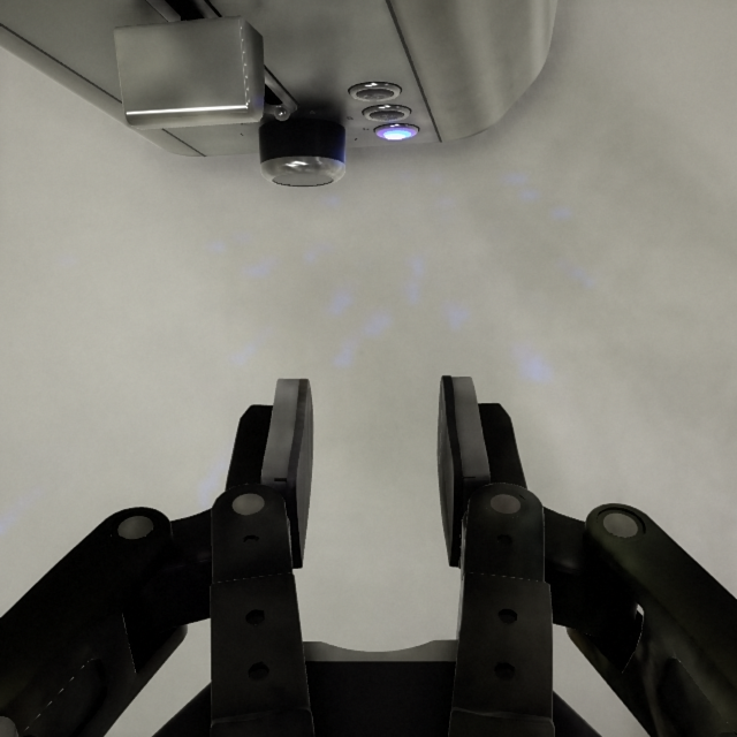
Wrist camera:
[request] Tell me whether the spot at [276, 203] sits left of the fingers. Answer yes or no.
[reply] Yes.
[request] Moving forward 24 centimetres along where it's aimed, does the hand stay short of the spot at [698, 331]? Answer yes or no.
[reply] No.
[request] Identify whether the spot at [530, 238] is left or right of the gripper in the image.
[reply] Right.
[request] How far past the fingertips, in the pointing direction, is the spot at [276, 203]? Roughly is fine. Write numbers in words.
[reply] Fourteen centimetres.
[request] Tell me which way, left or right, the TCP should go for the spot at [698, 331].
[reply] Right.
